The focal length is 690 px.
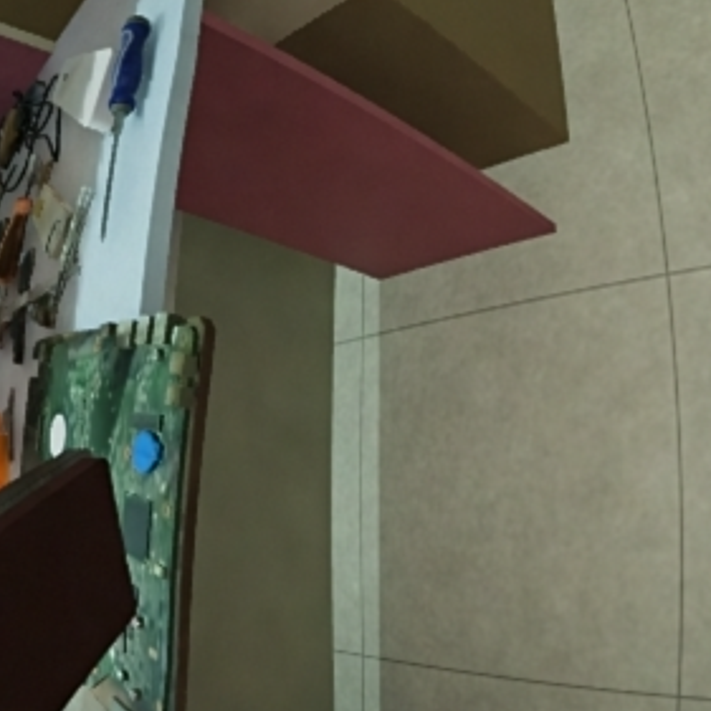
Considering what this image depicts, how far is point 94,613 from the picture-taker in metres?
0.071

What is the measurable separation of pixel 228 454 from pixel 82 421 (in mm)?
748

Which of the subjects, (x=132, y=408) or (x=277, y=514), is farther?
(x=277, y=514)

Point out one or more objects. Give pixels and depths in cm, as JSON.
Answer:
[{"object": "blue screwdriver", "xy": [125, 74], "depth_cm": 47.3}]

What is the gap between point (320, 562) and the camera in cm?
126.4

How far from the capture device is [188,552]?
32.7cm

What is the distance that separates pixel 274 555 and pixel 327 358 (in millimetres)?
400

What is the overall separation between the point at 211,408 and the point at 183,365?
836 millimetres

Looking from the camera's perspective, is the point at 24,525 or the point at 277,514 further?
the point at 277,514

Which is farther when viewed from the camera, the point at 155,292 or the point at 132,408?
the point at 155,292

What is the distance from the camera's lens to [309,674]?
1193 mm

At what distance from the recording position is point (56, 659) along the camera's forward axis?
62 millimetres

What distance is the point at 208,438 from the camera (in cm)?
113.6

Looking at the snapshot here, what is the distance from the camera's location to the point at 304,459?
1282 millimetres

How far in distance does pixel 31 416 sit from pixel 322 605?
882 millimetres

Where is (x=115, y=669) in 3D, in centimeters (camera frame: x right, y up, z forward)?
(-14.3, -17.5, 35.6)

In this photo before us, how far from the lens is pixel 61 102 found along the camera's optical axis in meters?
0.567

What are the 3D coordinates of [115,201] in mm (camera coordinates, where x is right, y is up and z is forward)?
(-174, 114, 477)
